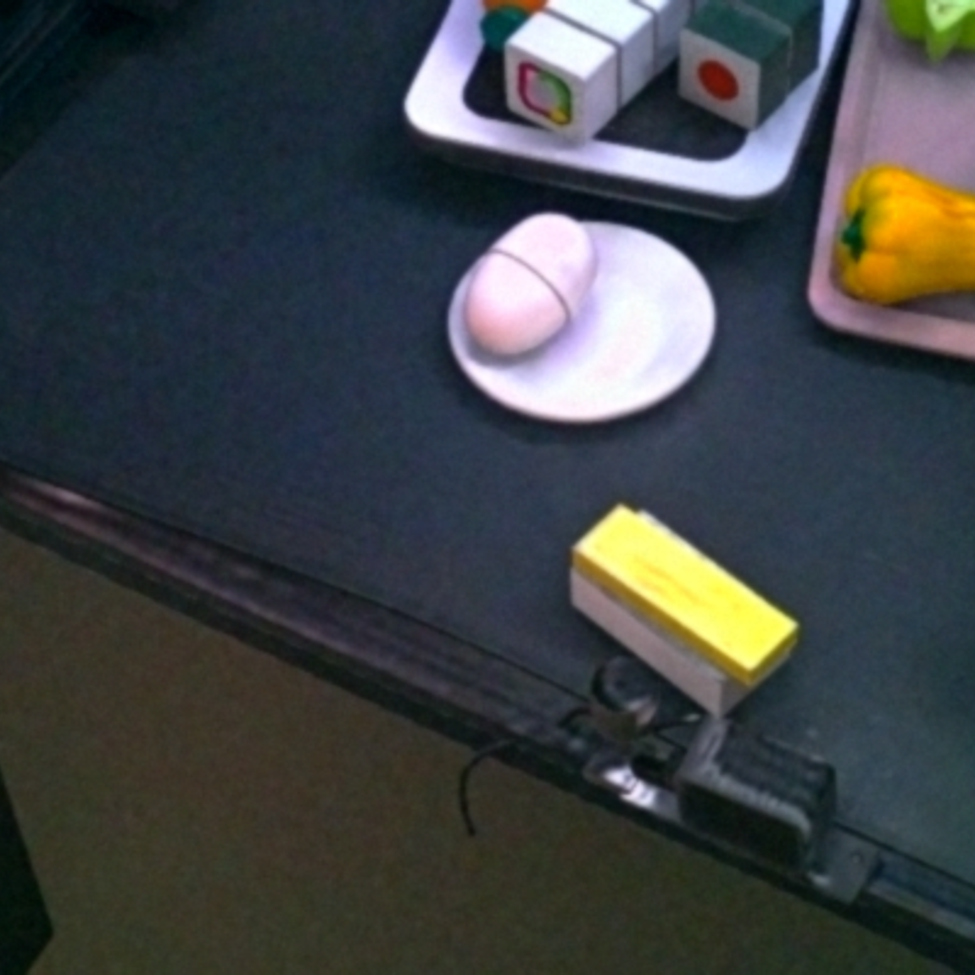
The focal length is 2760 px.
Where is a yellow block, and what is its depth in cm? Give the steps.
Pixel: (747, 642)
Edge pixels: (591, 531), (777, 658)
Size in pixels = sqrt((777 - 591)^2 + (658 - 531)^2) = 225 px
Actual size: about 7.9 cm
Distance = focal length * actual size / size in pixels = 2760 * 7.9 / 225 = 96.9 cm
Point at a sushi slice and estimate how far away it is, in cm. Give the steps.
Pixel: (744, 45)
Edge pixels: (680, 37), (787, 91)
Size in pixels = sqrt((787 - 680)^2 + (91 - 37)^2) = 120 px
Actual size: about 4.7 cm
Distance = focal length * actual size / size in pixels = 2760 * 4.7 / 120 = 108.1 cm
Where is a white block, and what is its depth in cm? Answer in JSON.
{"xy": [654, 649], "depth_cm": 94.5}
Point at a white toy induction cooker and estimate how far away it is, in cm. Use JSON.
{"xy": [466, 96], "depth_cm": 108.7}
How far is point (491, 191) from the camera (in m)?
1.102
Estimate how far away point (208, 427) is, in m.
1.039
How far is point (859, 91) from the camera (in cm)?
110.0
